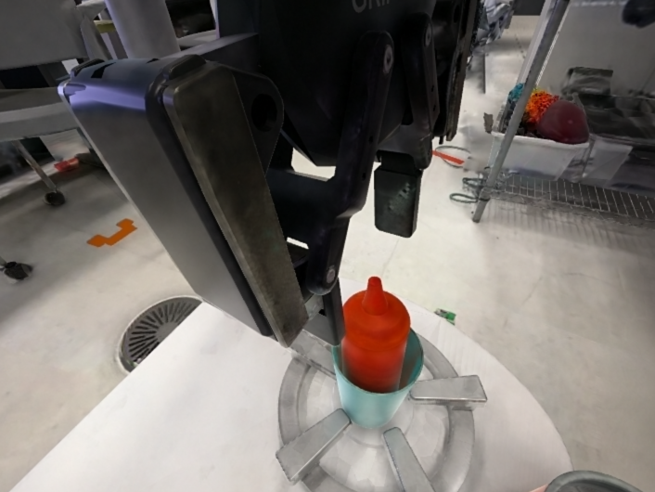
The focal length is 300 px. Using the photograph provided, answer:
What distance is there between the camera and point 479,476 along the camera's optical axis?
187 millimetres

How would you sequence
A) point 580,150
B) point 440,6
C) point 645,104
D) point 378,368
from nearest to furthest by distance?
1. point 440,6
2. point 378,368
3. point 580,150
4. point 645,104

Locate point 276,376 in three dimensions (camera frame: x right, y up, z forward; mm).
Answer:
(-40, -101, 234)

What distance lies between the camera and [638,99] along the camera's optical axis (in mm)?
1130

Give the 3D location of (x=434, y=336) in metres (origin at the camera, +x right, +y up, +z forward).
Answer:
(0.089, -0.075, 0.257)

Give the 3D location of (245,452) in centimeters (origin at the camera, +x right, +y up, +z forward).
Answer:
(-5.4, -13.5, 19.8)

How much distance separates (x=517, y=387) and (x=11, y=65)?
1.080 metres

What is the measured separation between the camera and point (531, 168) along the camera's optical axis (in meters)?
0.993

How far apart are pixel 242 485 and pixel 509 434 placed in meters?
0.174

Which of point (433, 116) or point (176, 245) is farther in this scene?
point (433, 116)

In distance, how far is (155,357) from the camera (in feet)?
0.811

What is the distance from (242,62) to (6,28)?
983 millimetres

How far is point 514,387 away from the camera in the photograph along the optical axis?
225mm

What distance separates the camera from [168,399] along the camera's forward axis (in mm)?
223

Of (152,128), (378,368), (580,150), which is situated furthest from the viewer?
(580,150)

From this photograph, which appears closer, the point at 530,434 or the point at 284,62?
the point at 284,62

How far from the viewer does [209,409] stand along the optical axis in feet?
0.713

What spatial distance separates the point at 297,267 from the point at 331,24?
0.185 feet

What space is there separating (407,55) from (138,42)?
0.127 metres

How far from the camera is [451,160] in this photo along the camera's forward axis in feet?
4.581

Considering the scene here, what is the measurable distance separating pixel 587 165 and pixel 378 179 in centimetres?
110.9

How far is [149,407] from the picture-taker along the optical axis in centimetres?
21.9

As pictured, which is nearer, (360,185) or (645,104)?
(360,185)
